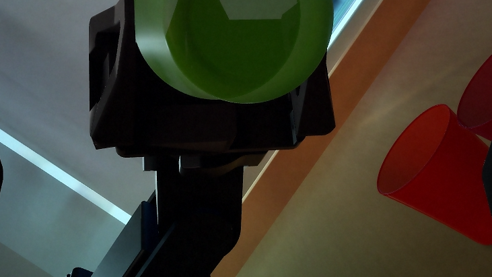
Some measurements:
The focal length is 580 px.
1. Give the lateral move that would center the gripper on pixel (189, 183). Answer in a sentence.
My estimate is 31 millimeters left.
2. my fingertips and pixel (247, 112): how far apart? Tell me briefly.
Estimated at 222 millimeters.
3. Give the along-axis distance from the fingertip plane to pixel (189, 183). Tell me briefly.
Looks like 205 millimeters.
